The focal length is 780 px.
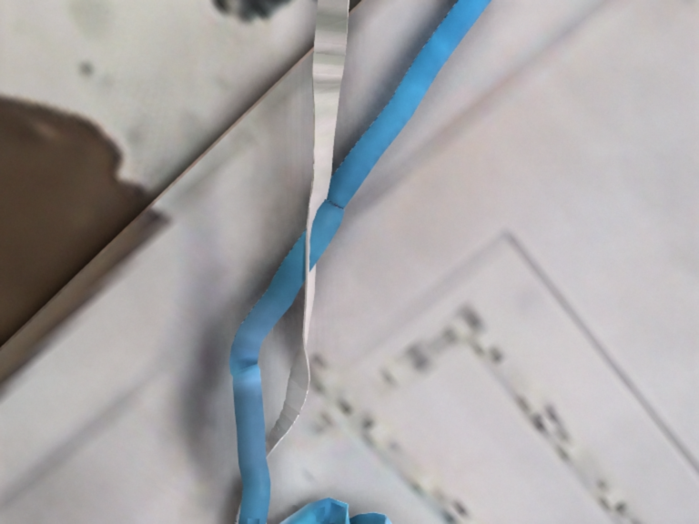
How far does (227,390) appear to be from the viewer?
17.1 cm

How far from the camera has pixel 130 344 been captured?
0.17 m

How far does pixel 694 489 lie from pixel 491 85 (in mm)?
106

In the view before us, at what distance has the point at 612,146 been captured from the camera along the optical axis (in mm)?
161

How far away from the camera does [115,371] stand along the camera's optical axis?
168 mm

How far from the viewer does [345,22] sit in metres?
0.14

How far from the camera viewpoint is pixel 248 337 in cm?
16.0

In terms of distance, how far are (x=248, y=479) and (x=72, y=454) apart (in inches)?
1.62

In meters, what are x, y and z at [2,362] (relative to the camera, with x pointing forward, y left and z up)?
(0.166, 0.074, -0.021)

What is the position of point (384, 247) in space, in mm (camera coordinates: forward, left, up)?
(164, -7, 3)

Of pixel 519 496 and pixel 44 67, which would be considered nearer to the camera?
pixel 44 67

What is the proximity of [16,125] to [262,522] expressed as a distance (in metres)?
0.10

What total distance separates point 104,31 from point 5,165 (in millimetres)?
35

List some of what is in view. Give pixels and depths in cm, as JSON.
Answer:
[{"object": "blue curled ribbon", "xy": [251, 379], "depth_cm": 16.0}, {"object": "long thin strip", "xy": [334, 30], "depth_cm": 14.1}]

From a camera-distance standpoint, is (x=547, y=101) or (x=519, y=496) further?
(x=519, y=496)

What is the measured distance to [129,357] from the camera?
0.17 metres

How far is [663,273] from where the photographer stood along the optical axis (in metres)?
0.17
